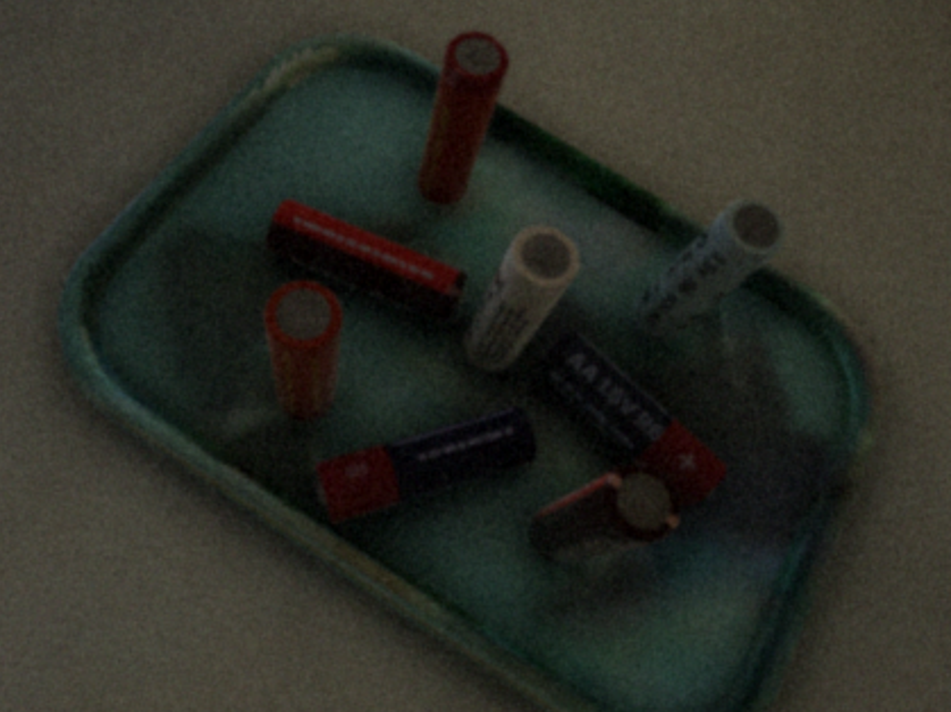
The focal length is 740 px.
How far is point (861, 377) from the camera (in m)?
0.188
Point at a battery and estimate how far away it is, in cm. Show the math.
Location: (602, 522)
Endpoints: (588, 483), (621, 550)
Size in the image = sqrt((621 - 588)**2 + (550 - 483)**2) = 75 px
Actual size ~ 1.3 cm
Depth = focal length * actual size / size in the image = 740 * 1.3 / 75 = 12.8 cm
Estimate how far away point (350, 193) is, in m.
0.194
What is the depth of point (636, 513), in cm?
12.4
